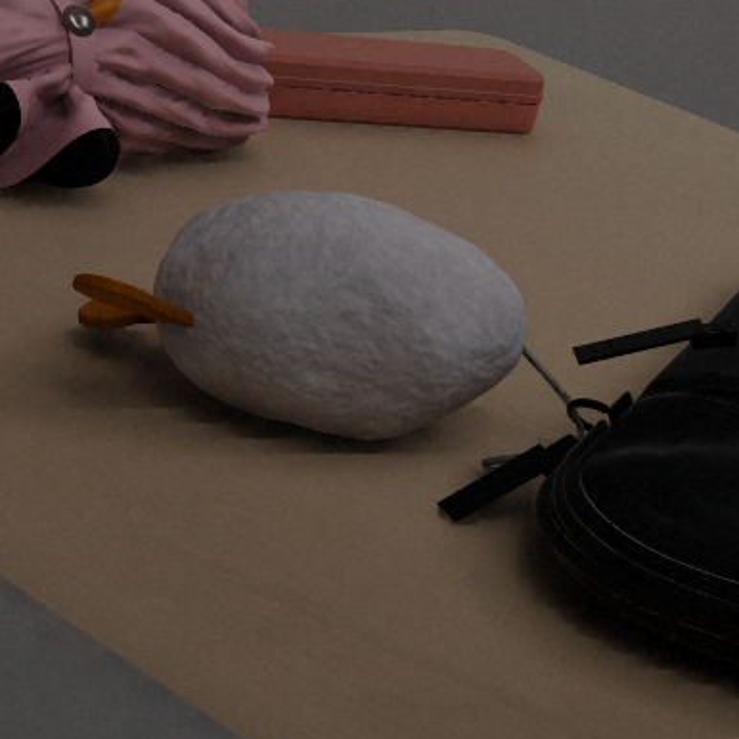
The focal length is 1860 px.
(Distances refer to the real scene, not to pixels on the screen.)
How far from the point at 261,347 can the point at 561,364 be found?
0.426ft

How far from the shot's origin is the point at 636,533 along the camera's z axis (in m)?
0.406

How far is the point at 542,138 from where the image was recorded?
2.610 feet

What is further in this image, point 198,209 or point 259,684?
point 198,209

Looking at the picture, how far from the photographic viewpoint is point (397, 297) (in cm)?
45.5

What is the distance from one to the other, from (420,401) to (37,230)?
0.177m

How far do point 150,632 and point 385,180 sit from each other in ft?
1.142

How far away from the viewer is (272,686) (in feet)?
1.203

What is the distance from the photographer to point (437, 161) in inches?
28.95

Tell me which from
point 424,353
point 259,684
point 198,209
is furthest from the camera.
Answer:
point 198,209

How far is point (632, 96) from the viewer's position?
89.9 centimetres

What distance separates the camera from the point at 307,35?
2.570 feet

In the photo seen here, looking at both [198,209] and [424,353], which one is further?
[198,209]

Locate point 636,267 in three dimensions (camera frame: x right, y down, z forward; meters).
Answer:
(0.094, -0.036, 0.653)

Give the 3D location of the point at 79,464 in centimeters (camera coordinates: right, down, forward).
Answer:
(-6.9, 2.2, 44.3)

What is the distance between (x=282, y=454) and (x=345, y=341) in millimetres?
34

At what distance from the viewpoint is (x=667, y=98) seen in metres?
1.215
